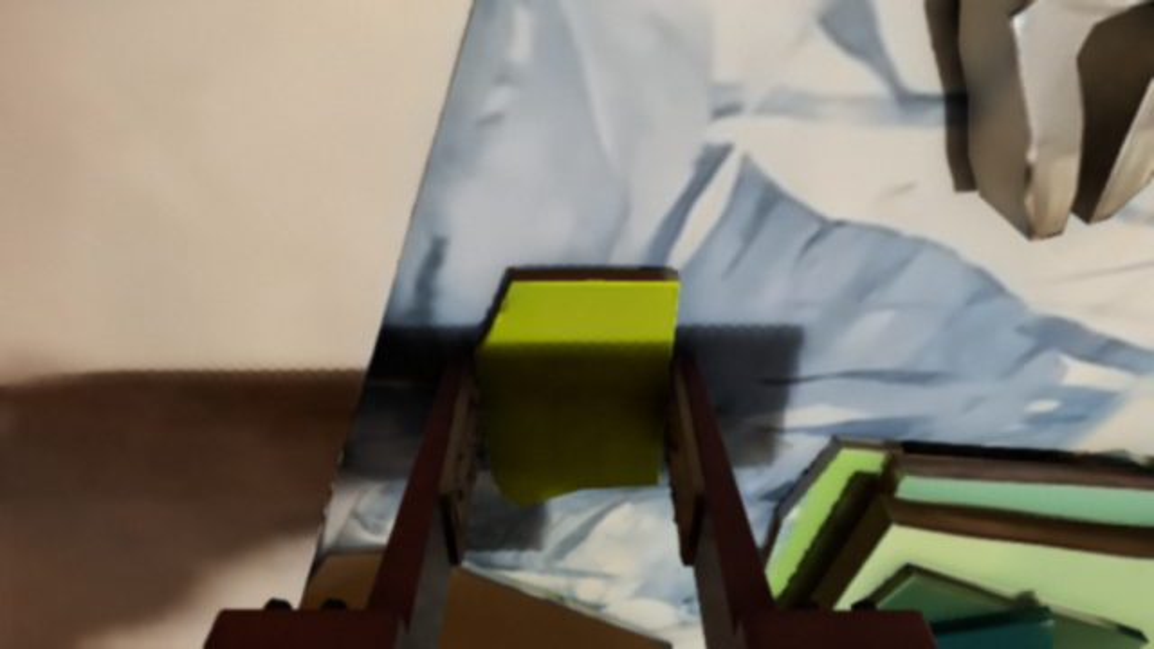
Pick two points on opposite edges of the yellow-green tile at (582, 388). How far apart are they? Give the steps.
Physical size: about 4.2 cm
Endpoints: (478, 388), (666, 388)
Size in pixels = 666 - 478 = 188 px
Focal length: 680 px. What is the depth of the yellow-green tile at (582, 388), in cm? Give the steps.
Distance = focal length * physical size / size in pixels = 680 * 4.2 / 188 = 15.2 cm
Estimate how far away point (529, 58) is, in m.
0.12
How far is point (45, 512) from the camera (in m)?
0.16
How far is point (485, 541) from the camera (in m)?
0.19
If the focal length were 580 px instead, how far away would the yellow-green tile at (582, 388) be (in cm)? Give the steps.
Distance = focal length * physical size / size in pixels = 580 * 4.2 / 188 = 13.0 cm
